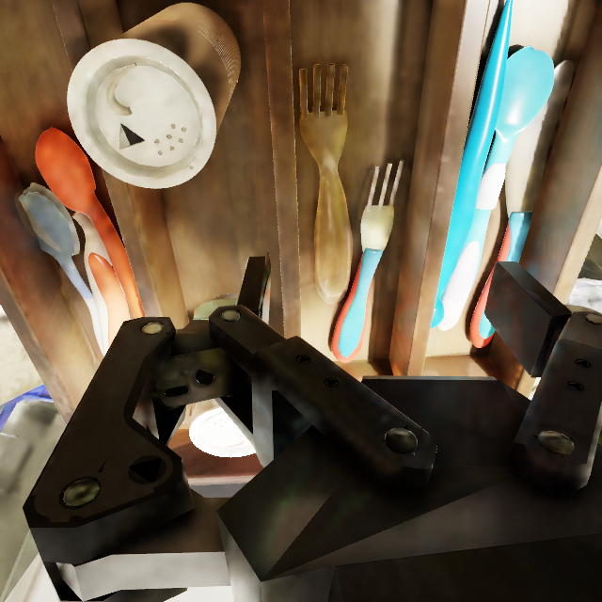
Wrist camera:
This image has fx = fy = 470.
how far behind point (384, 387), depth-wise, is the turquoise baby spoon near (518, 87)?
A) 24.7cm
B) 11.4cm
B
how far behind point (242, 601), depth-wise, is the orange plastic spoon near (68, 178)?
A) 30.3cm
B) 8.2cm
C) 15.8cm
C
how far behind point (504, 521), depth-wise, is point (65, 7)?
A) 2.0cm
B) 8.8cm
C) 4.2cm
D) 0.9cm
B
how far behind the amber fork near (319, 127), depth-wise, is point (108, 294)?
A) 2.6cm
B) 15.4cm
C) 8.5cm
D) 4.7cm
D
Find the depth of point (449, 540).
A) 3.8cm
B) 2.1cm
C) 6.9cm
C
